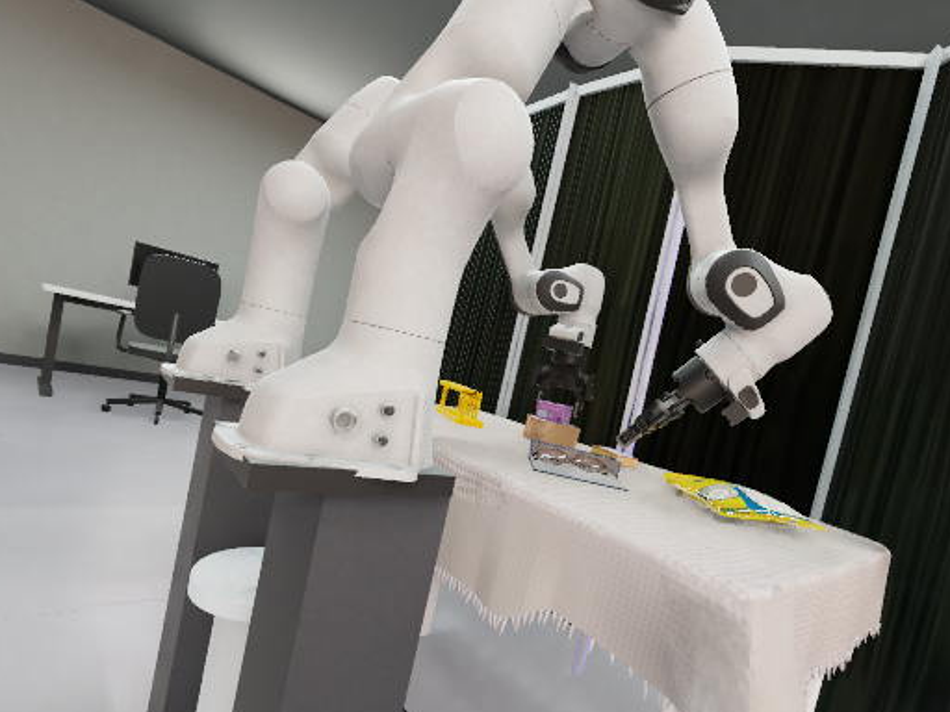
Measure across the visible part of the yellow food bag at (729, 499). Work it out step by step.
Actual size: about 24.4 cm
Opposite edges: (666, 481), (817, 525)
Size in pixels = sqrt((817 - 666)^2 + (525 - 481)^2) = 157 px
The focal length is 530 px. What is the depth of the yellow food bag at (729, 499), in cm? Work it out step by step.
Distance = focal length * actual size / size in pixels = 530 * 24.4 / 157 = 82.4 cm
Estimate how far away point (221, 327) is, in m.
0.899
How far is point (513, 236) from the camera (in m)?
1.186
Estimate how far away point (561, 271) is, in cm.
114.6
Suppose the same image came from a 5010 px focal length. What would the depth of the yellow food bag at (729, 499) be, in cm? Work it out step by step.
Distance = focal length * actual size / size in pixels = 5010 * 24.4 / 157 = 778.6 cm
